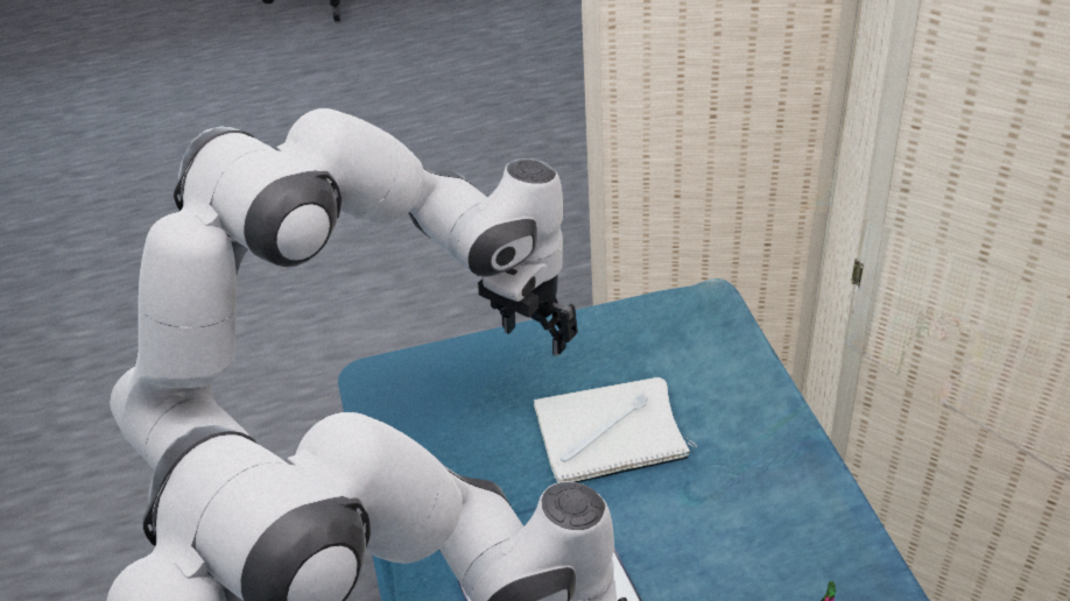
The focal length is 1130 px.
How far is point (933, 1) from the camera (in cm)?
151.3
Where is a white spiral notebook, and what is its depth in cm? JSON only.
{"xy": [625, 452], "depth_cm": 174.4}
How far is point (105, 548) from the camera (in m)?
2.653
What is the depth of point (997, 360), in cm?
180.4
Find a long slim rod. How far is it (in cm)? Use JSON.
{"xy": [577, 447], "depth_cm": 175.2}
